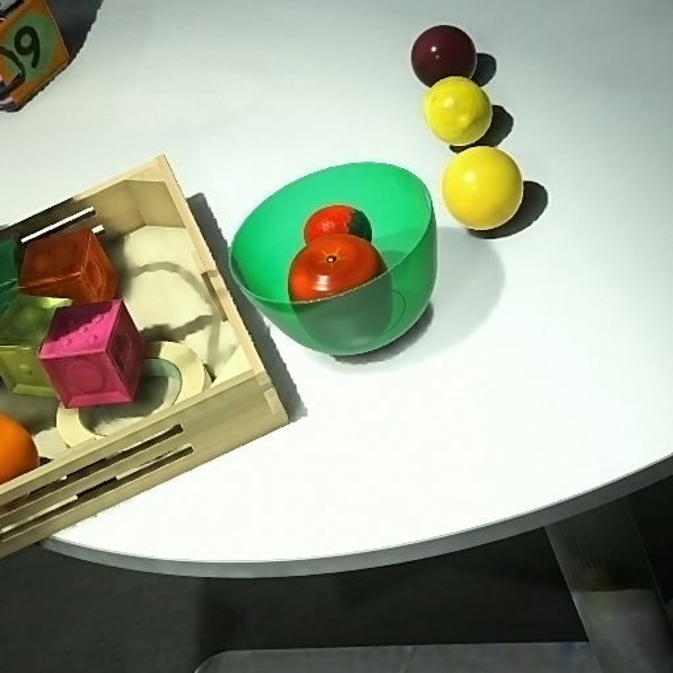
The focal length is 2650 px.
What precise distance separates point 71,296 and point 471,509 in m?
0.405

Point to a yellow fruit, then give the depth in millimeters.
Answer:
(469,199), 1888 millimeters

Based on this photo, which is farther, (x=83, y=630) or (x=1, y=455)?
(x=83, y=630)

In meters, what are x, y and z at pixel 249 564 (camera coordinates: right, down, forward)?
(-0.058, 0.150, 1.749)

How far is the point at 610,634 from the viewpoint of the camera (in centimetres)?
242.6

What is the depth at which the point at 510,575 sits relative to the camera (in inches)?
105.61

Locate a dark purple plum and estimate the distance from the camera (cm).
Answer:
[442, 42], 203.3 cm

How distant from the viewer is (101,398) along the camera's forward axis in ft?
6.167

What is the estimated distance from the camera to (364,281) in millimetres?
1818

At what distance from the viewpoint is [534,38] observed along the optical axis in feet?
6.828

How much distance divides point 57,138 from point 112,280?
0.772 feet

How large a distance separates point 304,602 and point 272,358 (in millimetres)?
897

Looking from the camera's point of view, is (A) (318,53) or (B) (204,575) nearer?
(B) (204,575)

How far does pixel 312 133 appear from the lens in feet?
6.842

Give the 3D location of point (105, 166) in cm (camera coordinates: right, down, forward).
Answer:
(-18.7, -13.8, 214.7)

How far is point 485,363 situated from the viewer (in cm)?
181.6

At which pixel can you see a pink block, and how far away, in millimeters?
[95, 345], 1854 millimeters

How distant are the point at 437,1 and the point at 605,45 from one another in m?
0.181

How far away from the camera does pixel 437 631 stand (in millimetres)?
2660

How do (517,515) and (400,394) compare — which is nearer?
(517,515)
